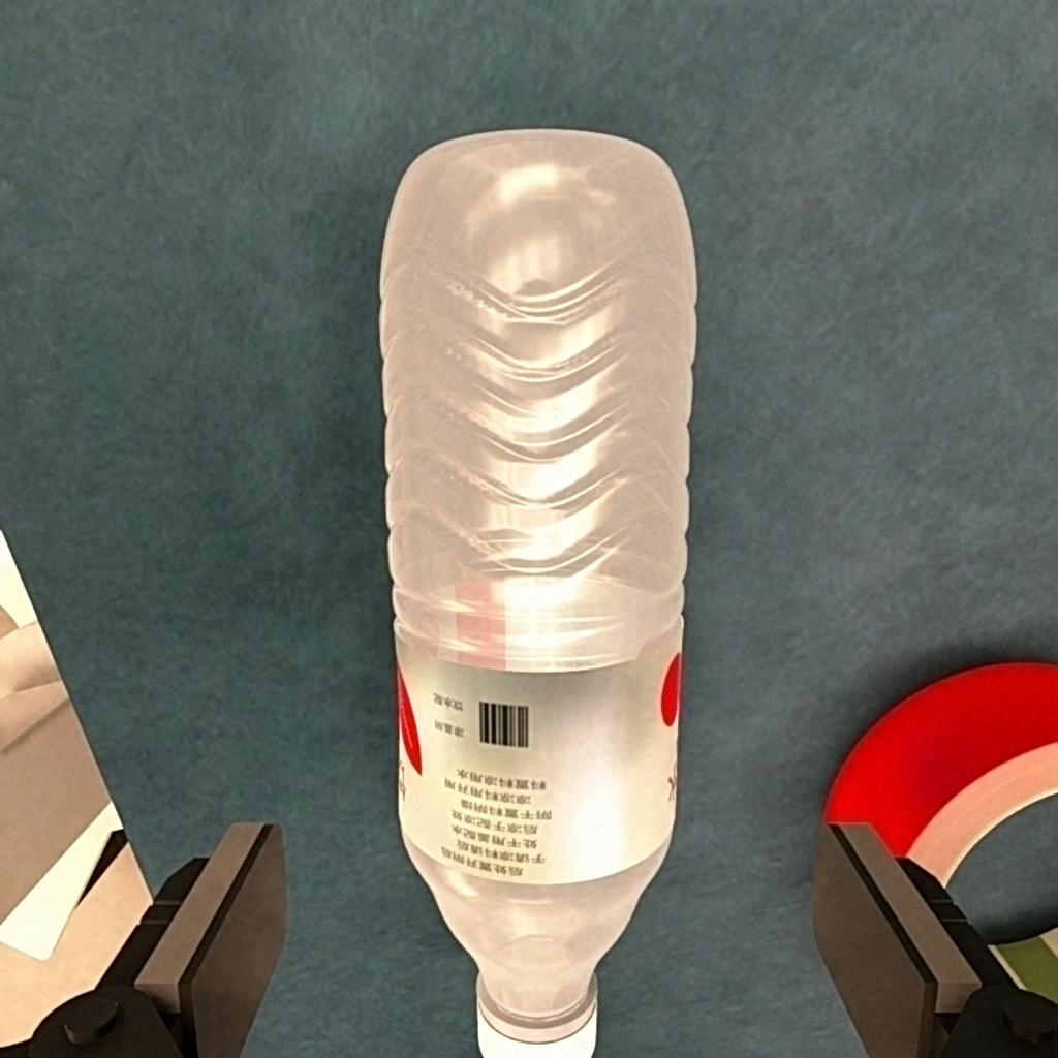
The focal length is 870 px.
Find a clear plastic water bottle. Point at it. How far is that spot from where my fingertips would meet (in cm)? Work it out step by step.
Where the fingertips would meet: at (549, 852), depth ~ 14.5 cm
Clear plastic water bottle: at (485, 469), depth ~ 16.8 cm
Forward = object depth - fingertip depth = 16.8 - 14.5 = 2.3 cm
Right of the fingertips ~ -1.2 cm
Down from the fingertips ~ -6.6 cm
Total distance = sqrt(forward**2 + right**2 + down**2) = sqrt(2.3**2 + (-1.2)**2 + (-6.6)**2) = 7.1 cm
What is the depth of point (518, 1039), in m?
0.218
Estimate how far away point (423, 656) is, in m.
0.185
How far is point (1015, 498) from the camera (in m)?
0.236
